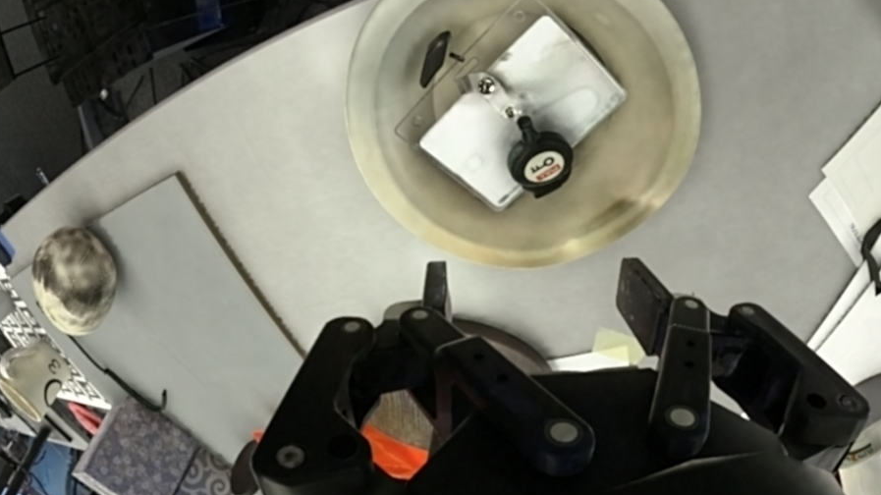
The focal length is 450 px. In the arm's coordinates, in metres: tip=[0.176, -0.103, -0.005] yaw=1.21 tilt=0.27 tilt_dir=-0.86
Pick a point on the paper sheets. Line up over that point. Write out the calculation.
Paper sheets: at (856, 189)
Going straight down, the gripper lands at: (527, 183)
Offset right in the image ≈ 0.218 m
Offset up in the image ≈ 0.022 m
Image right, in the arm's axes = (cos(yaw), sin(yaw)) = (cos(1.21), sin(1.21)) = (0.353, 0.936)
Image up, in the arm's axes = (-sin(yaw), cos(yaw)) = (-0.936, 0.353)
Move = offset right · image right + offset up · image up = 0.218 · (0.353, 0.936) + 0.022 · (-0.936, 0.353) = (0.056, 0.212) m
Target = tip + move = (0.176, -0.103) + (0.056, 0.212) = (0.232, 0.109) m
Distance to move = √(0.056² + 0.212²) = 0.219 m
Lined up to begin with (within 0.02 m)? 0.219 ≥ 0.02, so no
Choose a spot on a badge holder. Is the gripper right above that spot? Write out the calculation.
Badge holder: at (481, 128)
Going straight down, the gripper lands at: (527, 183)
Offset right in the image ≈ -0.024 m
Offset up in the image ≈ 0.038 m
Image right, in the arm's axes = (cos(yaw), sin(yaw)) = (cos(1.21), sin(1.21)) = (0.353, 0.936)
Image up, in the arm's axes = (-sin(yaw), cos(yaw)) = (-0.936, 0.353)
Move = offset right · image right + offset up · image up = -0.024 · (0.353, 0.936) + 0.038 · (-0.936, 0.353) = (-0.044, -0.009) m
Target = tip + move = (0.176, -0.103) + (-0.044, -0.009) = (0.132, -0.112) m
Distance to move = √((-0.044)² + (-0.009)²) = 0.045 m
Lined up (within 0.02 m)? 0.045 ≥ 0.02, so no
